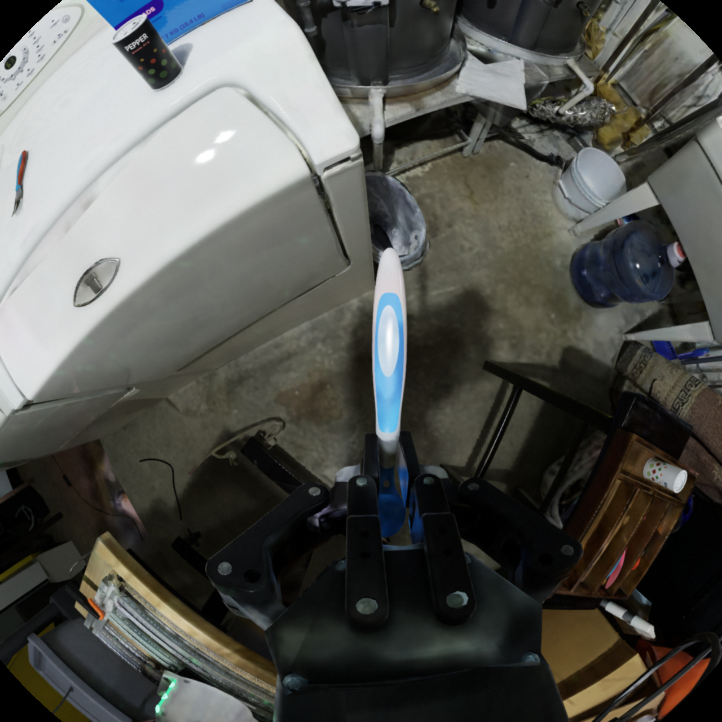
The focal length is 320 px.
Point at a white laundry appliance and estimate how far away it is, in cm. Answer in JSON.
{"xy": [188, 195], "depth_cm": 26.9}
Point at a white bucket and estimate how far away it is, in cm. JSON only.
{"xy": [601, 181], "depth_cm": 92.0}
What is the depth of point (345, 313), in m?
1.12
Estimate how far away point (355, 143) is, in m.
0.28
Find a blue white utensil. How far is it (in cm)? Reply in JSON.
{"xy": [388, 291], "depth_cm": 15.0}
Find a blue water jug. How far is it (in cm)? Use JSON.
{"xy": [634, 252], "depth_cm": 68.4}
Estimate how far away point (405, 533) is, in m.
1.13
